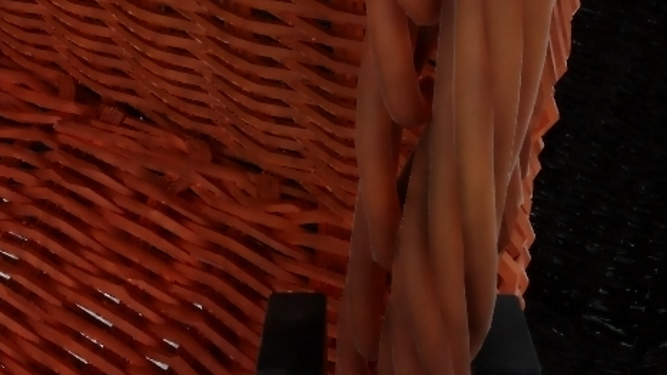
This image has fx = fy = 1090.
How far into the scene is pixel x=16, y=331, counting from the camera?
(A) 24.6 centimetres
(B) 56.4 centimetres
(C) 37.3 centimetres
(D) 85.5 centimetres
(A)
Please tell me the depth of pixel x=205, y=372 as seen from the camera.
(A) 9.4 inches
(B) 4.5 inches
(A)
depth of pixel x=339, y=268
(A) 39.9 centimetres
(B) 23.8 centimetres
(B)
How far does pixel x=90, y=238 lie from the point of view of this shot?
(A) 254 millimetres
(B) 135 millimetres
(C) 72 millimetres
(A)
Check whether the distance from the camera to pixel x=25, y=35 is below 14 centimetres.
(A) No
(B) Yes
(A)
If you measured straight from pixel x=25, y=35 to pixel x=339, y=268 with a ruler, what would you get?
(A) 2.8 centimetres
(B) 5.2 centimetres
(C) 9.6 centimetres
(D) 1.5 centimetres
(C)
